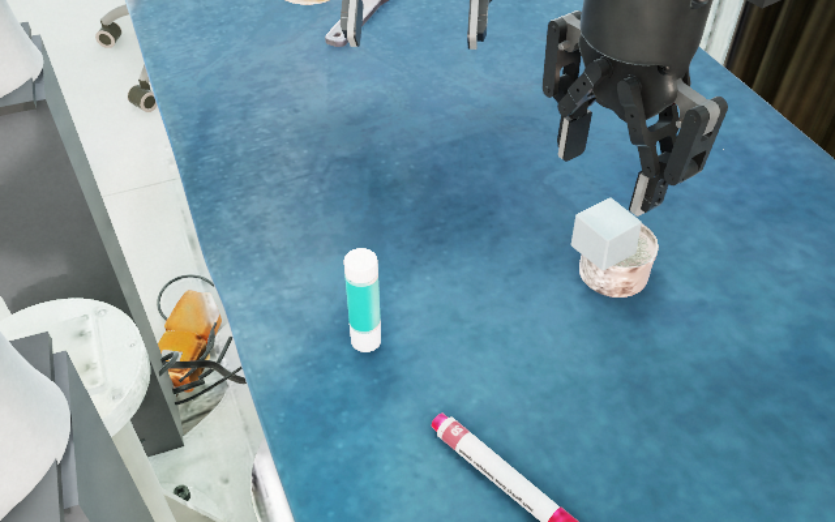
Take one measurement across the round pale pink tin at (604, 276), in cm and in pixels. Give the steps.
Physical size ≈ 5.6 cm
Edges: (579, 273), (647, 283)
Size in pixels = √((647 − 579)² + (283 − 273)²) = 69 px
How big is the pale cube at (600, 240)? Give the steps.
Physical size ≈ 5.0 cm
Edges: (586, 258), (626, 209)
Size in pixels = √((626 − 586)² + (258 − 209)²) = 63 px
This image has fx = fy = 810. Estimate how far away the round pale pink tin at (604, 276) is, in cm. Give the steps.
Depth = focal length × physical size / size in pixels = 810 × 5.6 / 69 = 65.7 cm
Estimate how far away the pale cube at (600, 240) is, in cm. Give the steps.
Depth = focal length × physical size / size in pixels = 810 × 5.0 / 63 = 64.3 cm
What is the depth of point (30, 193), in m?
0.953
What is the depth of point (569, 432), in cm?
59.1
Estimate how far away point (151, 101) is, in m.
2.087
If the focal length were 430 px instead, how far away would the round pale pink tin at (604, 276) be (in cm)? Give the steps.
Depth = focal length × physical size / size in pixels = 430 × 5.6 / 69 = 34.9 cm
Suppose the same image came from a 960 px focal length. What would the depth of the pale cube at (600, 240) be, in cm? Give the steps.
Depth = focal length × physical size / size in pixels = 960 × 5.0 / 63 = 76.2 cm
